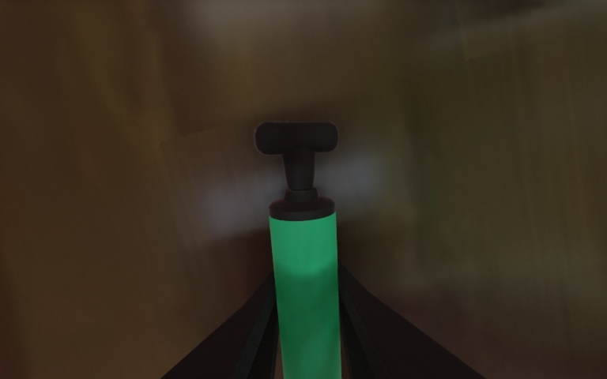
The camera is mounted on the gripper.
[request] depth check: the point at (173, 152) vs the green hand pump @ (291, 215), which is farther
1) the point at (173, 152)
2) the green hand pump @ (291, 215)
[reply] 1)
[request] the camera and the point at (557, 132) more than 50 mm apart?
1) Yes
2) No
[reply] 1)
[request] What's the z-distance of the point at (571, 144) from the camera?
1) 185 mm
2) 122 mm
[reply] 2)
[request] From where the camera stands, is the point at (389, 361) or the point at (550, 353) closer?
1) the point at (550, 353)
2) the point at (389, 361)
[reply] 2)
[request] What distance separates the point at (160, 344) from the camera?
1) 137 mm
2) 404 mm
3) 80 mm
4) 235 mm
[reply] 1)
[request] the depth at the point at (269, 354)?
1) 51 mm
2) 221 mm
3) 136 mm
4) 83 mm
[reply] 4)
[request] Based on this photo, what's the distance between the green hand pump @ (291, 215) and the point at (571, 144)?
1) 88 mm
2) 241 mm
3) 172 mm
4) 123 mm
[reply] 3)
